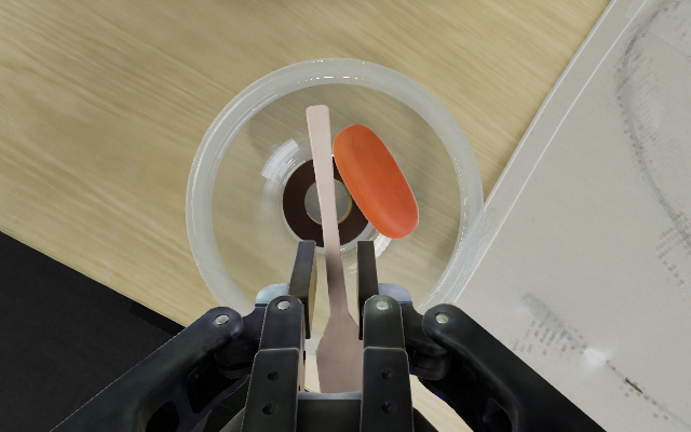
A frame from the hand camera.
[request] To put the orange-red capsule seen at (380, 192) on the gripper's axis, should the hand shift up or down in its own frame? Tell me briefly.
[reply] It's down in the gripper's frame.
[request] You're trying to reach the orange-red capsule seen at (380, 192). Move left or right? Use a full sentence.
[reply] To line up with the orange-red capsule seen at (380, 192), the gripper must shift right.
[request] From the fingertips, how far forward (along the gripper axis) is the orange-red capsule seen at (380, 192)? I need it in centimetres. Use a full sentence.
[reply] In the gripper's forward direction, the gap from the tips to the orange-red capsule seen at (380, 192) measures 9.6 centimetres.
